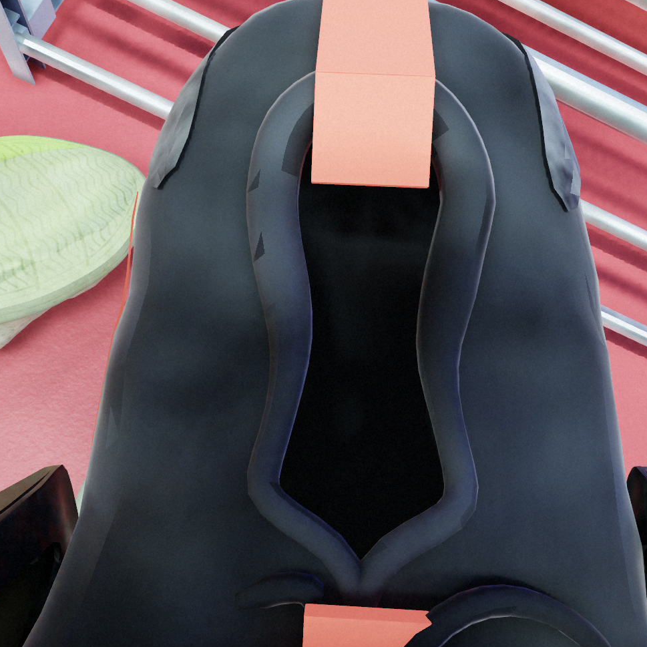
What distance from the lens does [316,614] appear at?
6.4 centimetres

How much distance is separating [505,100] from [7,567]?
0.323 ft

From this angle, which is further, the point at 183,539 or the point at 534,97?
the point at 534,97

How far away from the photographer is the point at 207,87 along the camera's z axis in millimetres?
103

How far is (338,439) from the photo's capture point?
107mm

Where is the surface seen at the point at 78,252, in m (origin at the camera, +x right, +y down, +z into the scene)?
(-0.130, -0.038, 0.331)

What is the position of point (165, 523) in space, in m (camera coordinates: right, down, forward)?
(-0.019, 0.024, 0.075)

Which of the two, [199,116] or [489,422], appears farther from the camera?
[199,116]

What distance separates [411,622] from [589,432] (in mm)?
37

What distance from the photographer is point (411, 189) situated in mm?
116

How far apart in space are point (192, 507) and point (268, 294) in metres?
0.029

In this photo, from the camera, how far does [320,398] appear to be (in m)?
0.110

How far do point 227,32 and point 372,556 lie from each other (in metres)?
0.093

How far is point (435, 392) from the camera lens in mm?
79

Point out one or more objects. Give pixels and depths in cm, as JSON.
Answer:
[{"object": "grey metal shoe rack", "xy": [25, 29], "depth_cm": 38.6}]

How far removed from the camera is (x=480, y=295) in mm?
88

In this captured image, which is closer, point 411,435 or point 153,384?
point 153,384

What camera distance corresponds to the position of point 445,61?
9.7 centimetres
